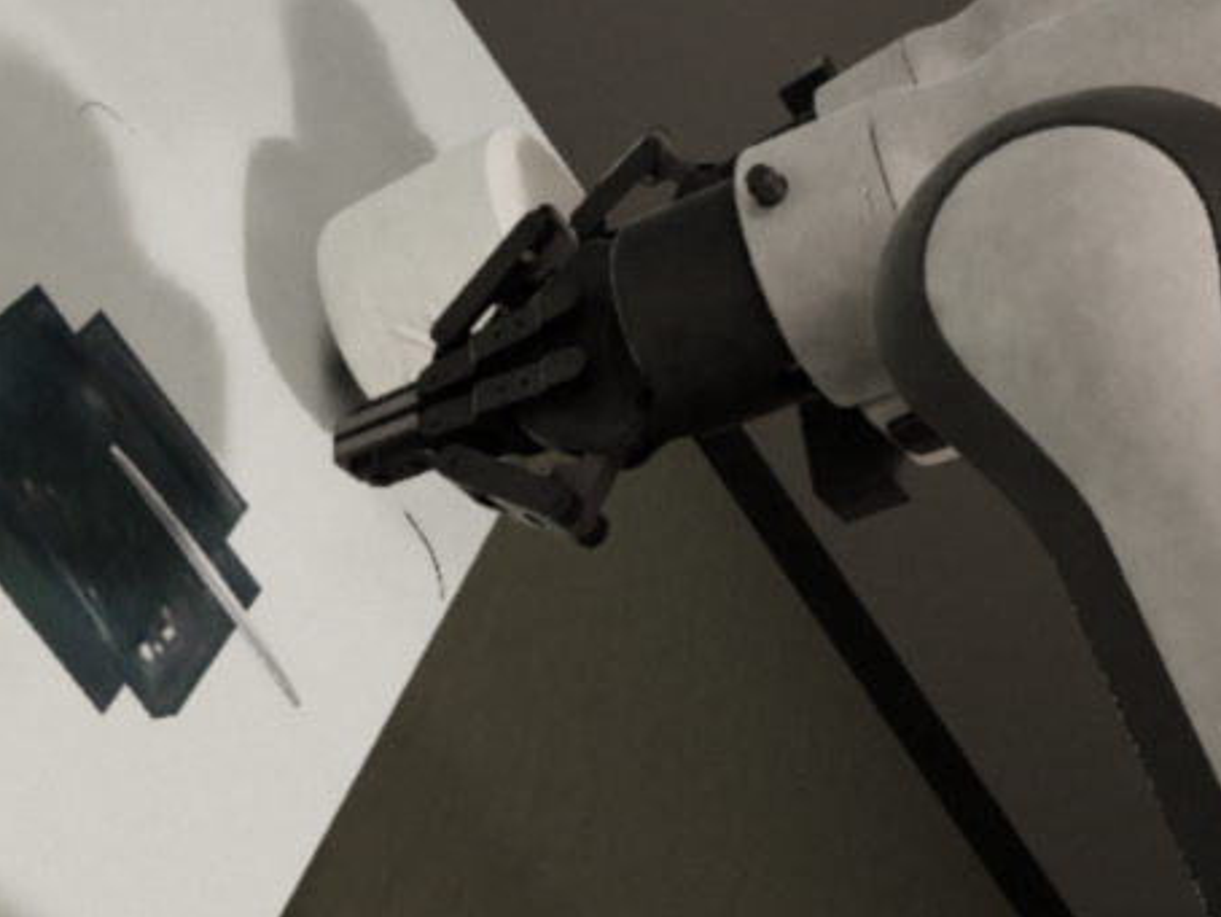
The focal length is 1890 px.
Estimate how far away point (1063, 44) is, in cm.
53.9
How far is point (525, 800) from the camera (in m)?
2.34
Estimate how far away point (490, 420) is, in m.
0.62
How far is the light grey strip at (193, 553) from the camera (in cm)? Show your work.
Real size ~ 13.0 cm
Edges: (114, 444), (298, 697)
Size in the image = sqrt((298 - 114)**2 + (697 - 444)**2) = 313 px
Depth = focal length * real size / size in the image = 1890 * 13.0 / 313 = 78.5 cm
